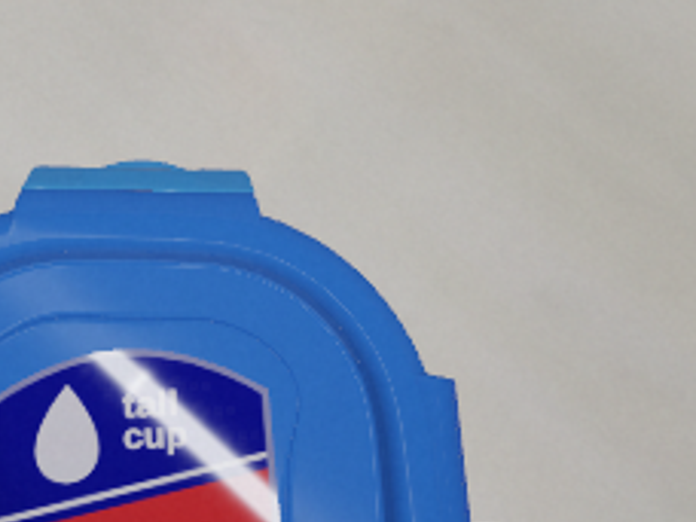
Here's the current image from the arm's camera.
Query: How far does the camera sit from the spot at 468,251?
A. 0.29 meters
B. 0.50 meters
C. 0.17 meters
Result: A
Query: distance the spot at 532,212 and the spot at 206,416
A. 0.24 meters
B. 0.49 meters
Result: A
Query: Tell me the distance from the viewpoint to the spot at 206,416.
A. 0.26 meters
B. 0.15 meters
C. 0.08 meters
D. 0.05 meters
Result: C
Query: Give the depth of the spot at 105,35 relative to the camera.
A. 0.51 meters
B. 1.02 meters
C. 2.01 meters
D. 0.26 meters
Result: D
